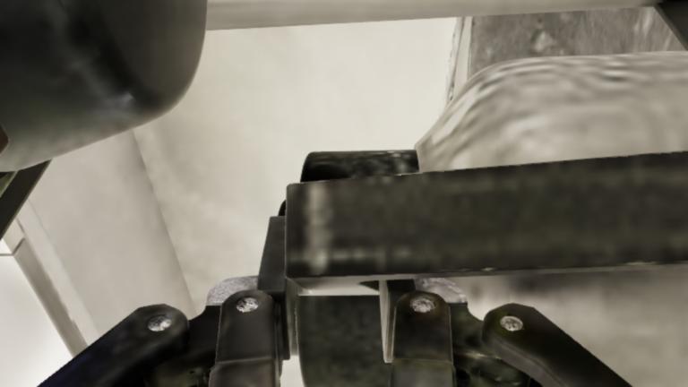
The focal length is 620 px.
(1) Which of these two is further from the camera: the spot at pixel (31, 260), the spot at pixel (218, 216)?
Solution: spot at pixel (218, 216)
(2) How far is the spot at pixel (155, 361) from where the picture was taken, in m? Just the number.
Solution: 0.124
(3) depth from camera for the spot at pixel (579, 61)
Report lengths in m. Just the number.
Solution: 0.205
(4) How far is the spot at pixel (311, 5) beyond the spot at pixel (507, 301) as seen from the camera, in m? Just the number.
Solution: 0.168
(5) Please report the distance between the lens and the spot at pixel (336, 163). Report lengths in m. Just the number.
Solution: 0.221
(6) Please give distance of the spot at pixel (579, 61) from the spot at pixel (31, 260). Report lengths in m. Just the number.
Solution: 0.417
